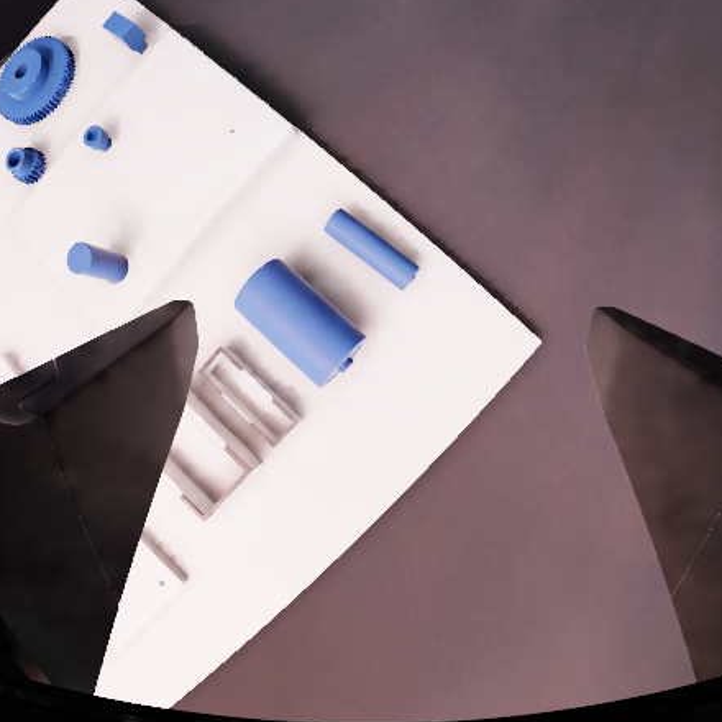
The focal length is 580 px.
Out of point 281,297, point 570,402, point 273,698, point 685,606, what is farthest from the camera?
point 273,698

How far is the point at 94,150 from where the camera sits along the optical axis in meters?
0.283

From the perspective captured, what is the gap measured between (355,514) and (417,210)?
15.9 centimetres

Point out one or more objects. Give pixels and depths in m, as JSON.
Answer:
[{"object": "large blue cylinder", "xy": [306, 343], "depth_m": 0.260}, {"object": "short blue cylinder", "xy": [99, 263], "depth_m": 0.262}, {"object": "thin blue cylinder", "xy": [355, 233], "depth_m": 0.274}]

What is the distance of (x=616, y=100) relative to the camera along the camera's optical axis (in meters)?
0.277

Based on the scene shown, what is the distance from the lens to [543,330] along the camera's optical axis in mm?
285

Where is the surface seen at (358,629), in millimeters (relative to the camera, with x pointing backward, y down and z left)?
(-300, 149, 2)

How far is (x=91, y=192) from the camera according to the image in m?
0.292

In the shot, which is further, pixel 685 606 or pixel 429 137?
pixel 429 137

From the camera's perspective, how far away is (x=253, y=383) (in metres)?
0.296

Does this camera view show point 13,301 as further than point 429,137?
Yes

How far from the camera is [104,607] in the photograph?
76 millimetres

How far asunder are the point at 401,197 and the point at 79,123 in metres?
0.204

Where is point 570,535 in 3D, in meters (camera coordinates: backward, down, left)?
(-0.286, 0.094, -0.110)

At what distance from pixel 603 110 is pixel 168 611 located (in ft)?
1.229

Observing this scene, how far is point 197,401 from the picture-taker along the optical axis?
0.973 ft

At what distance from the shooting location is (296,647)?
11.98 inches

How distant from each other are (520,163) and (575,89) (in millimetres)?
56
